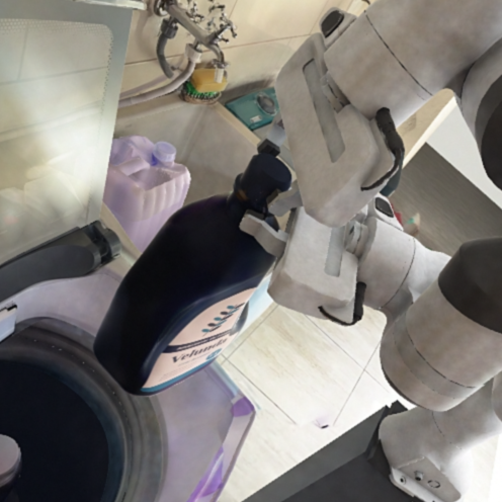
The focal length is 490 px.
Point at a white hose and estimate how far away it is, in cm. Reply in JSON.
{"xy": [179, 79], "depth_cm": 97.7}
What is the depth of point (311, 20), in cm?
160.3
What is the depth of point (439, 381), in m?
0.421
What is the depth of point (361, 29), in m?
0.371
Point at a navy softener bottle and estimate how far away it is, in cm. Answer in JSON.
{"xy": [148, 351], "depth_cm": 55.8}
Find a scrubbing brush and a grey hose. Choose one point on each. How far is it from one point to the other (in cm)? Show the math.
Scrubbing brush: pixel (207, 99), depth ≈ 122.8 cm
Grey hose: pixel (163, 38), depth ≈ 95.2 cm
Difference across the image ≈ 4.2 cm
Depth difference = 122.8 - 95.2 = 27.6 cm
Total distance = √(difference across the image² + depth difference²) = √(4.2² + 27.6²) = 27.9 cm
